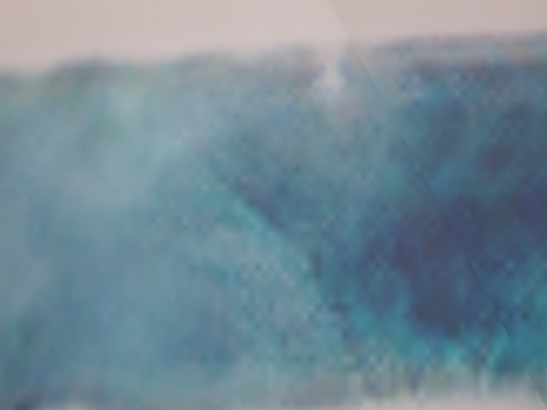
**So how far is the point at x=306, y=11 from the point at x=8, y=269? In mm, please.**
80

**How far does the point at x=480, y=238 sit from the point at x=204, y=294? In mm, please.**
54

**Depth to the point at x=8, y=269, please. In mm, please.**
267

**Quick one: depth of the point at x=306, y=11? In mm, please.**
256

